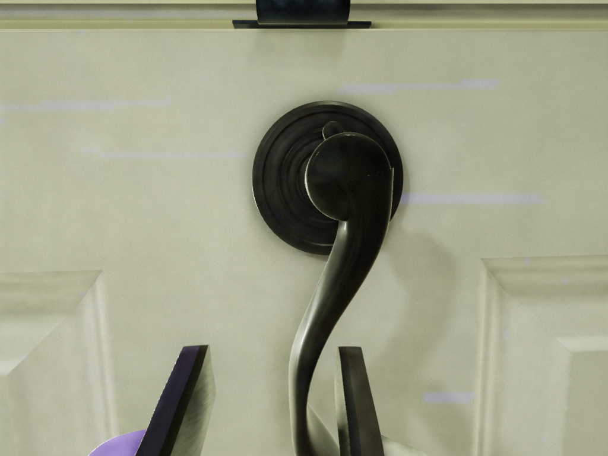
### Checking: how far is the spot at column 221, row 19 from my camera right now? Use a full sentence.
The camera depth at the spot at column 221, row 19 is 13.8 centimeters.

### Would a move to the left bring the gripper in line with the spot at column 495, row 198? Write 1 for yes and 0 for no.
0

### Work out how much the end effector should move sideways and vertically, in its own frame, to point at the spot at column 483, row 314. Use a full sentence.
The in-plane displacement from the gripper axis to the spot at column 483, row 314 amounts to 9.6 centimeters right and 2.0 centimeters down.

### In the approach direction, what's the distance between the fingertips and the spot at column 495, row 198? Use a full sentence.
Along the gripper's pointing direction, the spot at column 495, row 198 lies ahead of the fingertips by 6.5 centimeters.

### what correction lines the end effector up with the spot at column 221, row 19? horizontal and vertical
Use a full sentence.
Centering the claw on the spot at column 221, row 19 means moving it 2.6 centimeters left and 10.7 centimeters up.

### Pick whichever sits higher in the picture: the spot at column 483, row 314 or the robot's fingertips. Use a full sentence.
The spot at column 483, row 314 is higher in the picture.

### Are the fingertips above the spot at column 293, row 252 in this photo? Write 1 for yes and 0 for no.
0.

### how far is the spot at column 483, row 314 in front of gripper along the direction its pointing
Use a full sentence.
Counting only the direction the gripper points, the spot at column 483, row 314 is ahead of the jaw tips by 5.4 centimeters.

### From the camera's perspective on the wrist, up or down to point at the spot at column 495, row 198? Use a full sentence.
To point right at the spot at column 495, row 198, the image-frame shift for the gripper is up.

